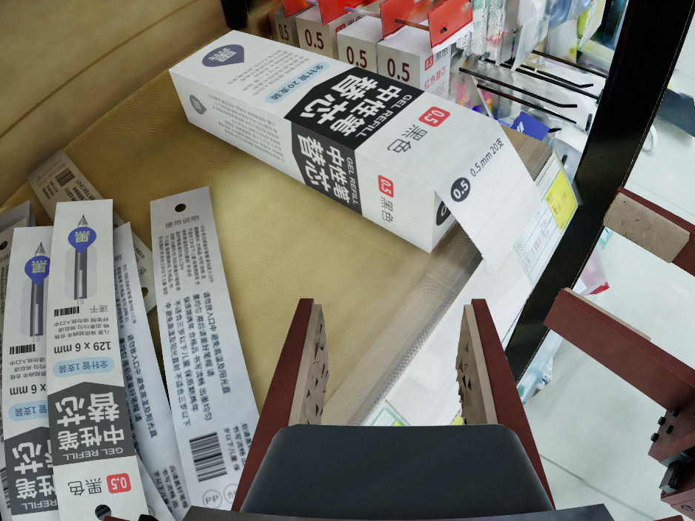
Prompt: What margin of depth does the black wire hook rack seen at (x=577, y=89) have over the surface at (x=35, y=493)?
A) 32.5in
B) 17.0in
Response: B

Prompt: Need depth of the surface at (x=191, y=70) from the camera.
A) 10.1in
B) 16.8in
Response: A

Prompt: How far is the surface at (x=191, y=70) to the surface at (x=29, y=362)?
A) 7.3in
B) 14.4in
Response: A

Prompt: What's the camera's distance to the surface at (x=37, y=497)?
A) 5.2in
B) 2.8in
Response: A

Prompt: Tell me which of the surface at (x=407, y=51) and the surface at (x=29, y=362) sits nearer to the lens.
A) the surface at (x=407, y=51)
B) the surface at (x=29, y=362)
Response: B

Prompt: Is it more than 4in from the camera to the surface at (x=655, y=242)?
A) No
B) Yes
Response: B

